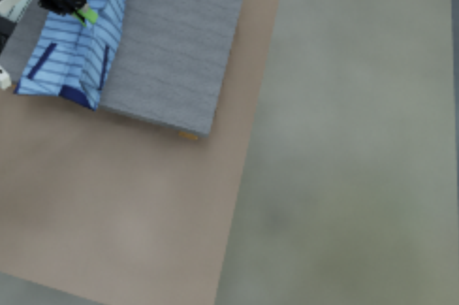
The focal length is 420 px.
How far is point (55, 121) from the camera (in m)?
0.92
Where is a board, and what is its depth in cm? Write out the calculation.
Location: (177, 93)
Endpoints: (122, 32), (227, 58)
Apparent size = √((227 − 122)² + (58 − 32)²) = 108 px
Physical size ≈ 23.9 cm
Depth = focal length × physical size ÷ apparent size = 420 × 23.9 ÷ 108 = 92.9 cm
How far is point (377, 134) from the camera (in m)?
2.00
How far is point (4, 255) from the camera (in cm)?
78.9
